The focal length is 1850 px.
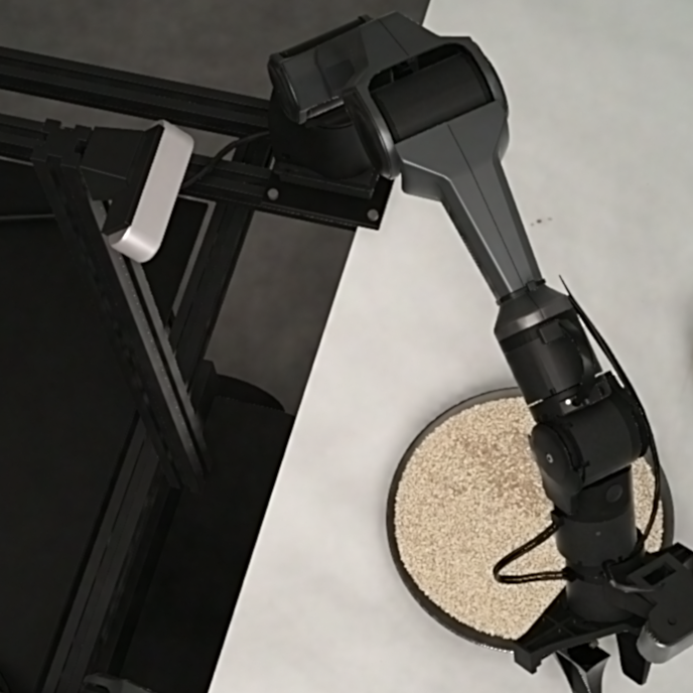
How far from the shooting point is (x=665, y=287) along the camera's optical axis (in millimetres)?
1632

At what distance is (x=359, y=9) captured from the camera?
106.44 inches

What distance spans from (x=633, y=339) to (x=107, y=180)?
2.073 ft

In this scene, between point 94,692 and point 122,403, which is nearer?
point 94,692

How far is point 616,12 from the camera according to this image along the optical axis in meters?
1.763

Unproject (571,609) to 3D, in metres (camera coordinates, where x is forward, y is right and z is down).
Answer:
(1.336, 0.163, 0.190)

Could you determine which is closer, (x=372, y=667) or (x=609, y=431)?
(x=609, y=431)

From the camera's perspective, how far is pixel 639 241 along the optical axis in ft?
5.427

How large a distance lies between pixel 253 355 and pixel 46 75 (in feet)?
2.517

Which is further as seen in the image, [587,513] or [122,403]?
[122,403]

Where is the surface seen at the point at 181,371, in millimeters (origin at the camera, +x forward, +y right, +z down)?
(1656, -148, 22)

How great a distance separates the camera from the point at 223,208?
1.728 meters

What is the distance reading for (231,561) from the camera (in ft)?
7.013

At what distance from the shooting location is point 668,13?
1.758m

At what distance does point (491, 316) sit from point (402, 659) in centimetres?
32.0

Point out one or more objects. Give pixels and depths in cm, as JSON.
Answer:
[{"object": "round metal dish", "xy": [448, 621], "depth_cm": 147.4}, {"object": "wire", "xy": [8, 691], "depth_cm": 149.9}]

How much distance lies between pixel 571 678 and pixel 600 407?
9.50 inches

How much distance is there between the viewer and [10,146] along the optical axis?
1746 millimetres
